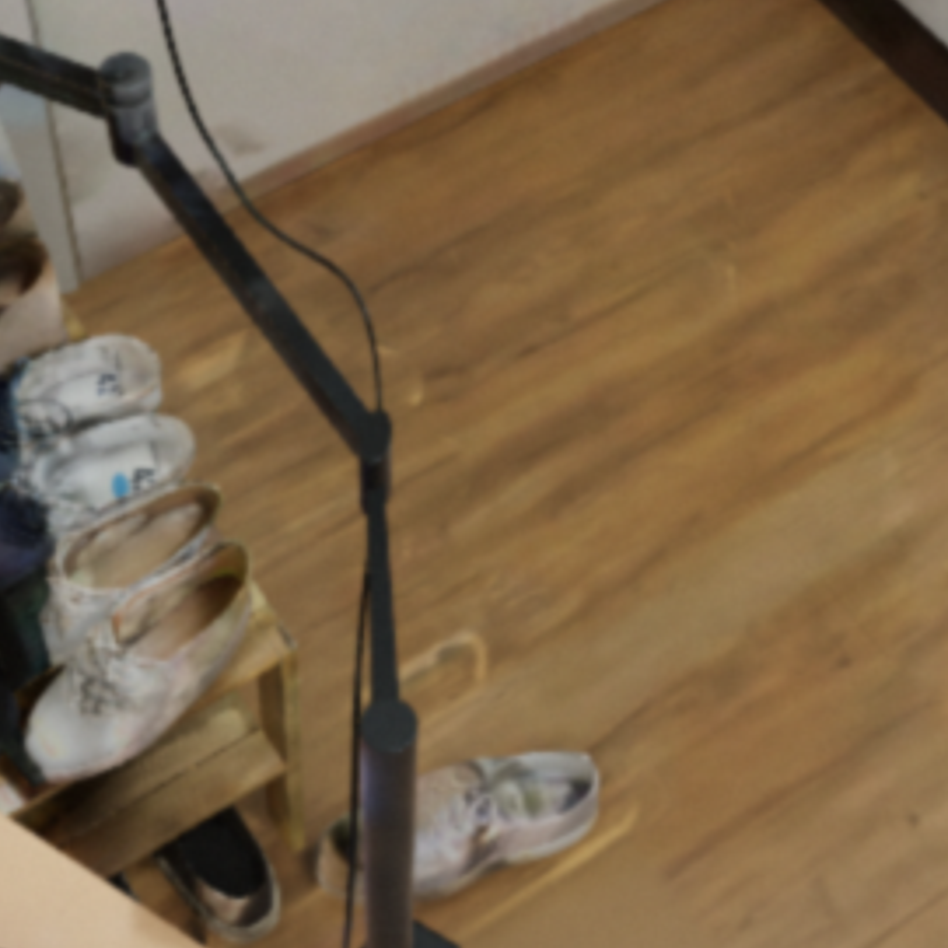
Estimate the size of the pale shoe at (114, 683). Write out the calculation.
True span ≈ 23.7 cm
Endpoints: (31, 762), (251, 554)
Apparent span = √((251 − 31)² + (762 − 554)²) = 303 px
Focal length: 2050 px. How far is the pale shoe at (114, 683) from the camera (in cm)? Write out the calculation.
Distance from the camera = focal length × true span / apparent span = 2050 × 23.7 / 303 = 160.3 cm
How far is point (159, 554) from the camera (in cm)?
171.0
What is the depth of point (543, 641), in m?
2.172
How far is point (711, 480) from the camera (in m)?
2.299
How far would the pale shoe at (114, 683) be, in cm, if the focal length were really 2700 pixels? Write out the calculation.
Distance from the camera = focal length × true span / apparent span = 2700 × 23.7 / 303 = 211.2 cm
